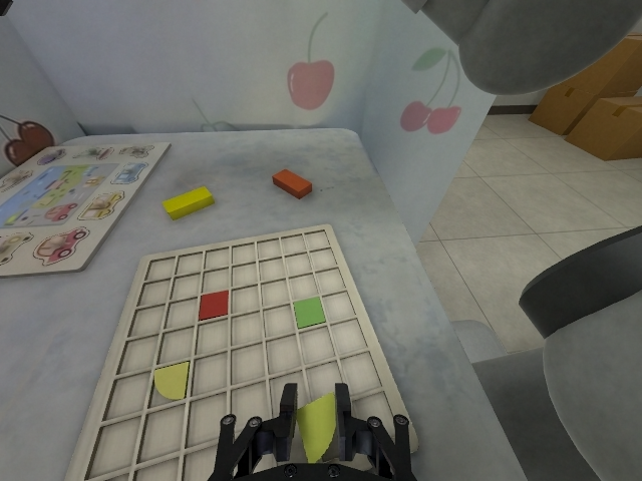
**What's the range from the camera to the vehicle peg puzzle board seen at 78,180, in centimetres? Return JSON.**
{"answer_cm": 34.4}

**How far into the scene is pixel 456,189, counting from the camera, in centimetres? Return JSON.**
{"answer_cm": 158.9}

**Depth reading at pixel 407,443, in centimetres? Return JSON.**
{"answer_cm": 9.7}

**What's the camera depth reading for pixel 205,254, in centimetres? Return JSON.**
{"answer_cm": 25.3}

